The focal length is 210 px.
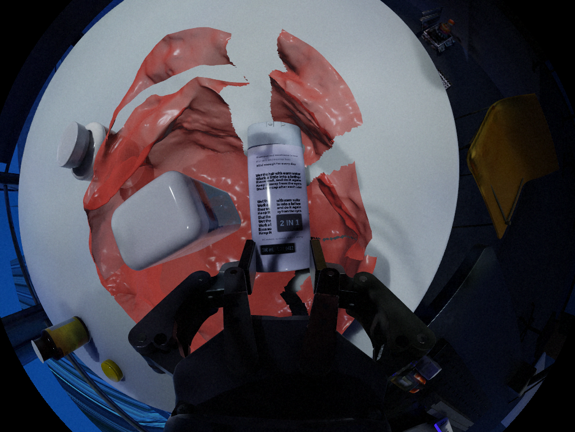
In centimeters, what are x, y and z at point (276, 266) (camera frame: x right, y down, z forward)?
(-0.8, 3.6, 14.6)

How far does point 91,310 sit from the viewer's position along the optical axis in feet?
0.627

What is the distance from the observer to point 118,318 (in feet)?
0.624

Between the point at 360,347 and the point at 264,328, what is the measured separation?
0.539 feet

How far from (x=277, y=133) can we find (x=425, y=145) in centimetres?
16.2

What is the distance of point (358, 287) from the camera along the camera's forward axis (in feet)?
0.339

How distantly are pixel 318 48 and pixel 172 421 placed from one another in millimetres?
305

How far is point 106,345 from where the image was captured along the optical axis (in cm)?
19.0

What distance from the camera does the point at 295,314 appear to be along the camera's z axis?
0.612 ft

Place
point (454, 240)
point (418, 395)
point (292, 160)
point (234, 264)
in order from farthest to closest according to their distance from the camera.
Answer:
1. point (454, 240)
2. point (418, 395)
3. point (292, 160)
4. point (234, 264)

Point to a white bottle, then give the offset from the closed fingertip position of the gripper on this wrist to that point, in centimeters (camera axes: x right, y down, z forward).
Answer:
(265,167), offset (-1.3, -6.3, -0.6)

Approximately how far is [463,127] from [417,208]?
183.5 cm

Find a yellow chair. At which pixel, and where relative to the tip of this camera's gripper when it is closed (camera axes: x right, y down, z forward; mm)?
(498, 173), offset (859, -198, 367)

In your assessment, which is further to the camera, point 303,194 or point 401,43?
point 401,43

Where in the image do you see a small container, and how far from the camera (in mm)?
[180,229], 90 mm

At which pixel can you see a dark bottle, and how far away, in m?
(79, 326), 0.176 m

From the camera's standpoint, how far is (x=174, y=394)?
188 mm

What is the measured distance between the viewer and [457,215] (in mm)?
1221

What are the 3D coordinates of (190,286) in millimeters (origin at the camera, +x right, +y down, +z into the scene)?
(-52, 38, 100)

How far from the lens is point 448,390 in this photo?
0.584ft
